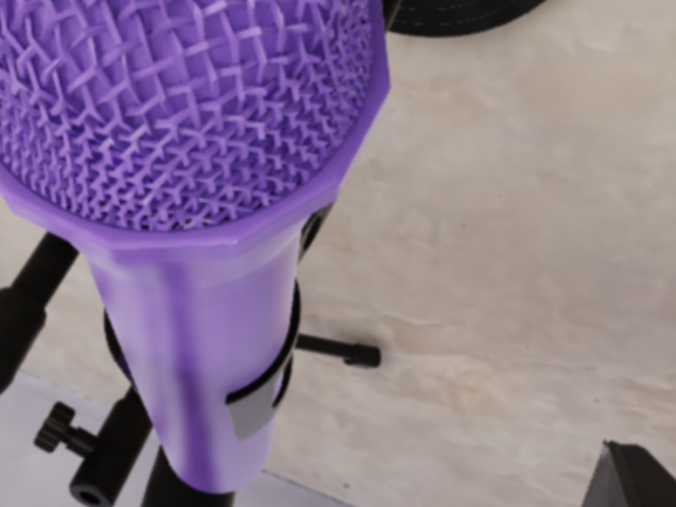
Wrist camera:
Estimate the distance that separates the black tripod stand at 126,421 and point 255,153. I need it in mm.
322 mm
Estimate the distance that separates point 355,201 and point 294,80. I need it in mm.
373 mm
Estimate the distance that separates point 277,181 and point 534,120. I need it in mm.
311 mm
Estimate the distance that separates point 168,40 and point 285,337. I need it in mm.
114 mm
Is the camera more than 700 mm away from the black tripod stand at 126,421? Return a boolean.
false
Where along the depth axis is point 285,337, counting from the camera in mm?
203 mm
